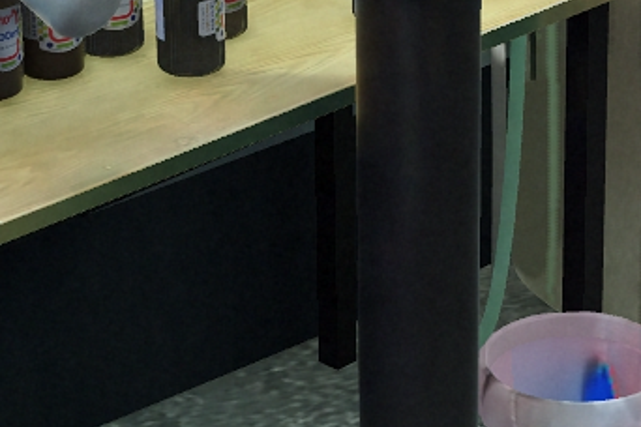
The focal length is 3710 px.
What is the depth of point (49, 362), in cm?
475.8
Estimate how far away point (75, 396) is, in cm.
481.2
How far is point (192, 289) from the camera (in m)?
4.894
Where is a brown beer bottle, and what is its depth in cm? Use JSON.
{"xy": [188, 34], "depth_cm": 404.4}
